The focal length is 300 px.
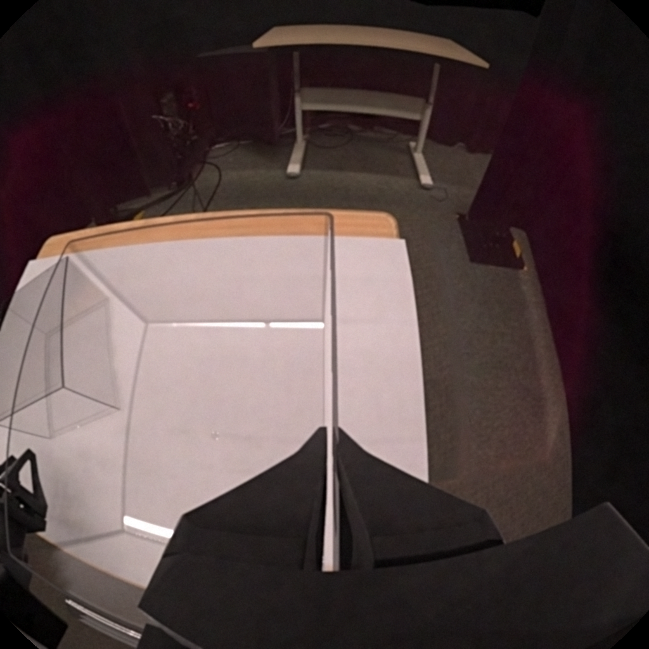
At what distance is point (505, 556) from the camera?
0.024 metres

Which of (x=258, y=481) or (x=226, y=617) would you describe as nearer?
(x=226, y=617)

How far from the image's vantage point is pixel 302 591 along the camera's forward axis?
0.024 m

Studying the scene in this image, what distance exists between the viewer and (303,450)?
7.2cm

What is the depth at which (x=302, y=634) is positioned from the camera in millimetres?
19

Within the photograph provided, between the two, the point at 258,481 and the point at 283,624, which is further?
the point at 258,481

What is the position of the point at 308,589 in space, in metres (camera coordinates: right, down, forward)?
(-0.002, 0.030, 0.024)

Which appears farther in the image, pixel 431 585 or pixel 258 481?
pixel 258 481

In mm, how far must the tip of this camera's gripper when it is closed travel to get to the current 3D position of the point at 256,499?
67

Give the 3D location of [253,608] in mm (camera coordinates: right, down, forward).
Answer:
(-8, 31, 21)

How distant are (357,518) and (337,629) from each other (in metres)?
0.021

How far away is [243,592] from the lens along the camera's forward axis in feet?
0.076

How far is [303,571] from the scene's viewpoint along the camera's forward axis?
26mm

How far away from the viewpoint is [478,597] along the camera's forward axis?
0.068 ft

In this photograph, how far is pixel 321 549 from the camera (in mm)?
69

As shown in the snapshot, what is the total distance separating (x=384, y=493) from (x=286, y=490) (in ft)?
0.056

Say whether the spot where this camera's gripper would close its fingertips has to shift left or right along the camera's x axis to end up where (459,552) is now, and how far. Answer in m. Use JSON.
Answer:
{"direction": "right", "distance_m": 0.016}

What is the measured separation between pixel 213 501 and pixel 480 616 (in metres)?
0.042

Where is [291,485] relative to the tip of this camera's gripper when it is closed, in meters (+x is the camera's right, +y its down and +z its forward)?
(-0.008, -0.014, -0.057)

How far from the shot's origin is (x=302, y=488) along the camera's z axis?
0.157 ft

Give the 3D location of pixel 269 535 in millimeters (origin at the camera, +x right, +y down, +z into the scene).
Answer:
(-7, 27, 31)

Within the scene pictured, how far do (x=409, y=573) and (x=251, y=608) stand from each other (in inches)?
0.72
